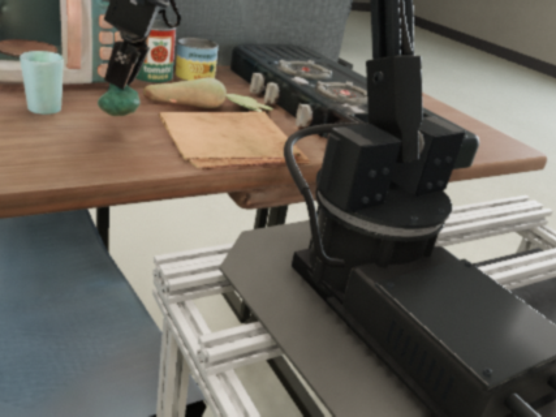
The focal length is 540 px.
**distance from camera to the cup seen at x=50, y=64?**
about 65.0 cm

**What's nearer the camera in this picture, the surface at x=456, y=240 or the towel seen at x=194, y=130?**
the surface at x=456, y=240

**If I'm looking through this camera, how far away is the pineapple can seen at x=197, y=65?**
about 88.3 cm

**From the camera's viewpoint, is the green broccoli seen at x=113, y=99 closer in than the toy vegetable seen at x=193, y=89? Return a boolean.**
true

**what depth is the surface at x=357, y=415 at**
about 31.5 cm

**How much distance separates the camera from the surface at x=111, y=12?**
about 60.2 cm

